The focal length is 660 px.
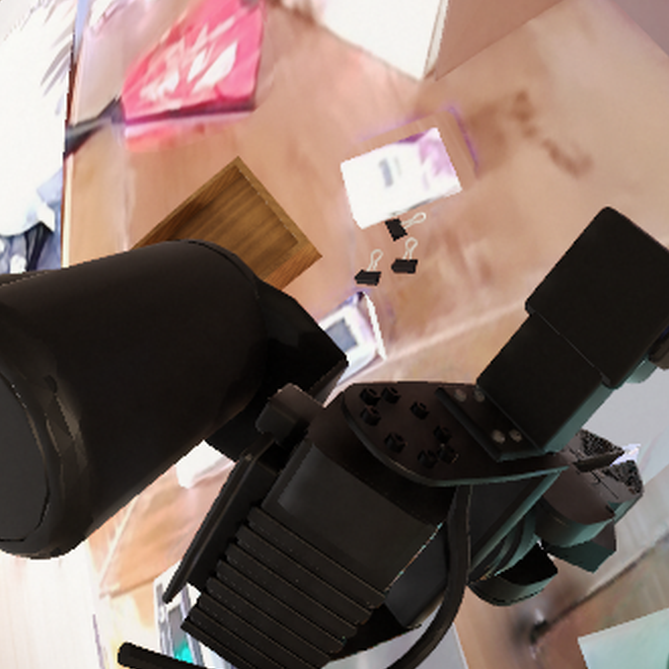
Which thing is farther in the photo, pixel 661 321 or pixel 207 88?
pixel 207 88

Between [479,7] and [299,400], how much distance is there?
0.548m

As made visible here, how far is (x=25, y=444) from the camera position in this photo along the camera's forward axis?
14.7 centimetres

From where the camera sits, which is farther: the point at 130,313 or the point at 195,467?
the point at 195,467

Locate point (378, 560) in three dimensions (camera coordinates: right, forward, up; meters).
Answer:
(0.010, 0.158, -0.056)

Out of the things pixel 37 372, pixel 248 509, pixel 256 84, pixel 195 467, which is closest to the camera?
pixel 37 372

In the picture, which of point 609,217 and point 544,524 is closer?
point 609,217

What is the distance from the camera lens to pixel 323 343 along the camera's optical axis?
238 mm

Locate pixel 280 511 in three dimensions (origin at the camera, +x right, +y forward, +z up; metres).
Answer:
(-0.014, 0.165, -0.045)

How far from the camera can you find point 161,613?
0.468 meters

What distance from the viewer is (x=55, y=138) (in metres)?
1.512

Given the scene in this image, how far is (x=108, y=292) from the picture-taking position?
179 millimetres

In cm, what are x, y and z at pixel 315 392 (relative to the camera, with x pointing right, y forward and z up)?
(-0.6, 20.4, -1.8)

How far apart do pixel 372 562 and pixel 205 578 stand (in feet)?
0.183

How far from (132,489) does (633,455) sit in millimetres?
316

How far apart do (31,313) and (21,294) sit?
1.0 centimetres

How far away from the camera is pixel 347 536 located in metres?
0.159

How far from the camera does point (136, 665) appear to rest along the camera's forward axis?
15.7 centimetres

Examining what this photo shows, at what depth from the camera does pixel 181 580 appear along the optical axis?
0.180 metres

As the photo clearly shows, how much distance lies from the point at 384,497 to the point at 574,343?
8.3 centimetres

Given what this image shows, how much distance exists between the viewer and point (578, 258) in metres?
0.198

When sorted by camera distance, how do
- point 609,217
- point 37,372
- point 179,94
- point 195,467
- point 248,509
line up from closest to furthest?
point 37,372
point 248,509
point 609,217
point 195,467
point 179,94

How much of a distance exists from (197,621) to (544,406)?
126 mm
